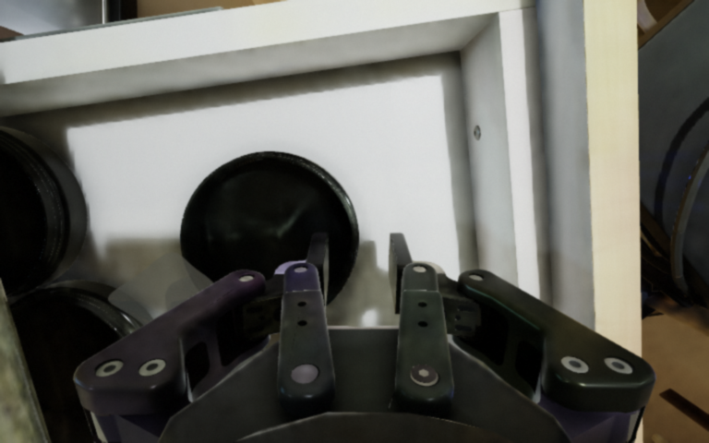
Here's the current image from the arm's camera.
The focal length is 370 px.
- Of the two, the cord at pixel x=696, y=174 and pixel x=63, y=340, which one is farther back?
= pixel x=63, y=340
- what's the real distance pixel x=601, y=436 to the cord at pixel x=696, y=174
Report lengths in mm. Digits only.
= 173
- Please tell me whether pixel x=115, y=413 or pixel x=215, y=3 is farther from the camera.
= pixel x=215, y=3
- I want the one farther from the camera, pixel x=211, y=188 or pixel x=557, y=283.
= pixel x=211, y=188
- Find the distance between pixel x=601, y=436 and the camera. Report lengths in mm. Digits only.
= 84
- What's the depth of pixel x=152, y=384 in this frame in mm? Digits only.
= 82
